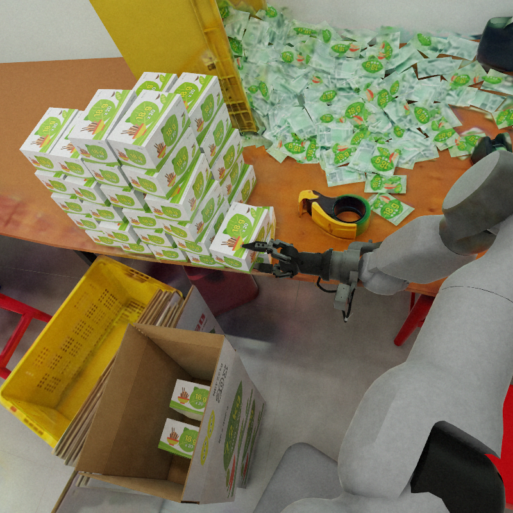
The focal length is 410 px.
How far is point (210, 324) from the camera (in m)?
1.393
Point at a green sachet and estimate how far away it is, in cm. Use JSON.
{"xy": [378, 204], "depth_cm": 104.7}
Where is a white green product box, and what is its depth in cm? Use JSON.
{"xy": [154, 181], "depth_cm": 81.1}
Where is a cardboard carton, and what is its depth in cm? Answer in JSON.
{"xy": [133, 392], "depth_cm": 92.4}
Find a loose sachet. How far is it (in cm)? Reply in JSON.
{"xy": [374, 185], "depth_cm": 107.7}
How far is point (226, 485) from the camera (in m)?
0.967
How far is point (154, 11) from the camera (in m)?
0.966
